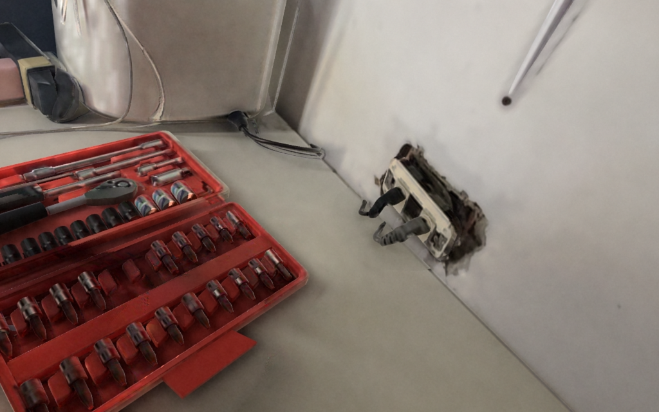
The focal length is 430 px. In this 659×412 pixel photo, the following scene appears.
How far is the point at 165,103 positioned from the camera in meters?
0.549

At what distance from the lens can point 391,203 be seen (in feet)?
1.631

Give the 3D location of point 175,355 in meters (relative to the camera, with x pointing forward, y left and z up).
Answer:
(0.335, 0.119, -0.115)

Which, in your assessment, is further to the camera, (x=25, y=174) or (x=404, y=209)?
(x=404, y=209)

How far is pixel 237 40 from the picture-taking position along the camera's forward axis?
536mm

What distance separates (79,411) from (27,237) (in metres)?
0.162

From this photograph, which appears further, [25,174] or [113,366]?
[25,174]

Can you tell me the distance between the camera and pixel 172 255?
0.400 metres

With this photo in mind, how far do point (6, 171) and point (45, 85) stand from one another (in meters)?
0.130

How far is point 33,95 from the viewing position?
50.0 cm

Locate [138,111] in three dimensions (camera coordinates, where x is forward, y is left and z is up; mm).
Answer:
(539, 238, 117)

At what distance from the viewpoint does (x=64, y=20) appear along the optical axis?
1.430 ft

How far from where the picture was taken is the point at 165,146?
51.2 centimetres

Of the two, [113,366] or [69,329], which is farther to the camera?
[69,329]

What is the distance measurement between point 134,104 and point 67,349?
32.2 centimetres

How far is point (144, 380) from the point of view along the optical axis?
302 millimetres

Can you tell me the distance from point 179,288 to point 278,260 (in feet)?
0.311

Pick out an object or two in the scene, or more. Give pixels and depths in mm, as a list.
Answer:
- wall outlet [401,176]: 500 mm
- silver extension bar [87,174]: 436 mm
- ratchet wrench [107,196]: 415 mm
- grey plug [409,227]: 473 mm
- bit socket [104,356]: 305 mm
